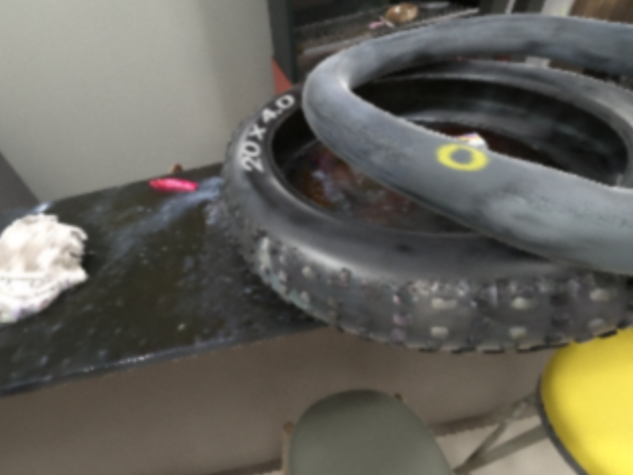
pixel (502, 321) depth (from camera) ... 294 mm.
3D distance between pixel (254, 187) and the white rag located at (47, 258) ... 325 mm.
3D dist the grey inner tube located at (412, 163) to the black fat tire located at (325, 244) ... 103 mm.
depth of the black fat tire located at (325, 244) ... 321 mm.
